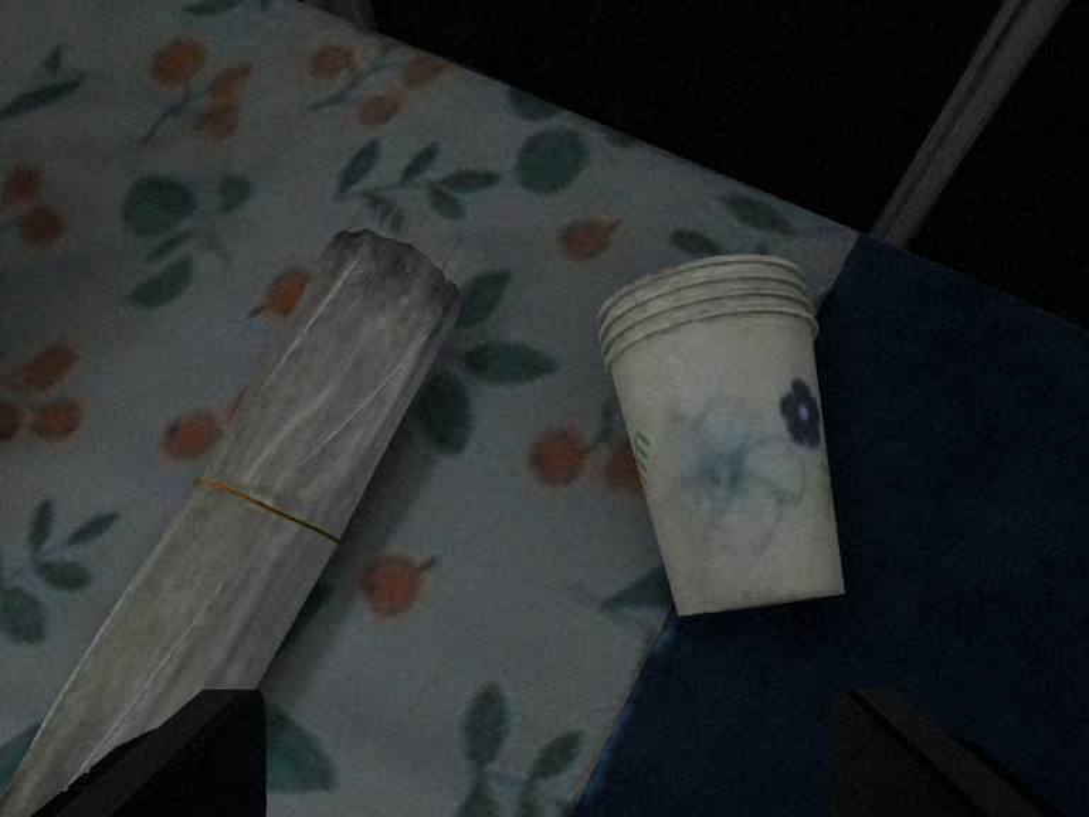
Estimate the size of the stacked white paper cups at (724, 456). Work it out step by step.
True size: about 10.5 cm
Opposite edges: (698, 259), (745, 608)
Apparent size = sqrt((745 - 698)^2 + (608 - 259)^2) = 352 px
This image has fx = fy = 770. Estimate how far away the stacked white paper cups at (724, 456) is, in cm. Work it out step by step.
Depth = focal length * true size / apparent size = 770 * 10.5 / 352 = 23.0 cm
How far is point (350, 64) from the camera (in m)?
0.38
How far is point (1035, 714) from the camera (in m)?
0.25
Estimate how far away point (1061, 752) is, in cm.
24.4
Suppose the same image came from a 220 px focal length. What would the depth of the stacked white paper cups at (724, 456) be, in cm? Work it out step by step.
Depth = focal length * true size / apparent size = 220 * 10.5 / 352 = 6.6 cm
